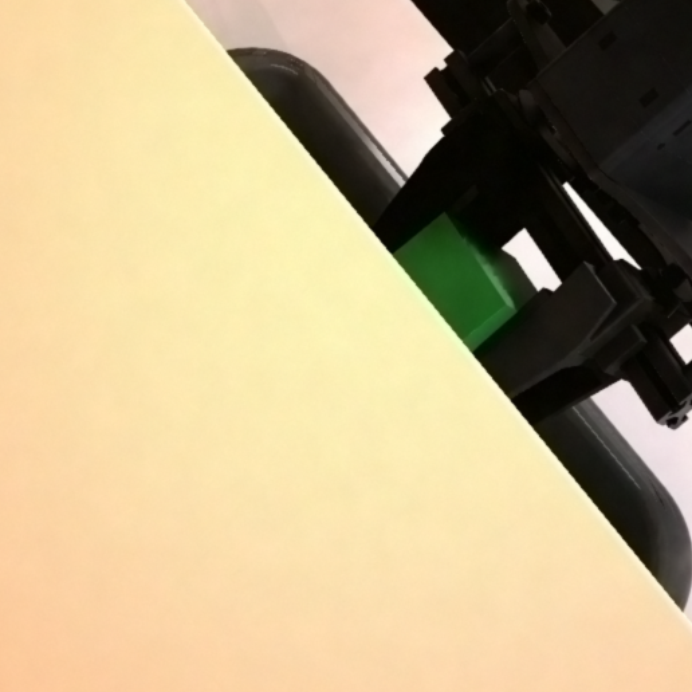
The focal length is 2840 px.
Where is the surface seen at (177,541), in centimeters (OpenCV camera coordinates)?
(-2.4, 2.8, 41.0)

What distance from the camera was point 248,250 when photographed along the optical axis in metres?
0.43

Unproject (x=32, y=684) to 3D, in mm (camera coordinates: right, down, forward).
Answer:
(-44, 47, 401)

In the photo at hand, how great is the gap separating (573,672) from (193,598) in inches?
2.15

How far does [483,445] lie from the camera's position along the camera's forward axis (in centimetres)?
41.5

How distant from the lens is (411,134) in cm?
90.0

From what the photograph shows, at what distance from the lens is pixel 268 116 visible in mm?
440

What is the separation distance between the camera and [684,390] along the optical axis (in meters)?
0.58

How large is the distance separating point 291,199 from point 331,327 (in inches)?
0.90

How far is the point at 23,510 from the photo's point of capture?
413mm

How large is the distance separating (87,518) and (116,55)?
0.257 feet

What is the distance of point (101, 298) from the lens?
428 millimetres

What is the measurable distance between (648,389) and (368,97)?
341mm

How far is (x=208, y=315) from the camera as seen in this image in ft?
1.40

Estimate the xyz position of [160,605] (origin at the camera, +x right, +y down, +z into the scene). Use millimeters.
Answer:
(-26, 37, 406)

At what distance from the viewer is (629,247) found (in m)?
1.50
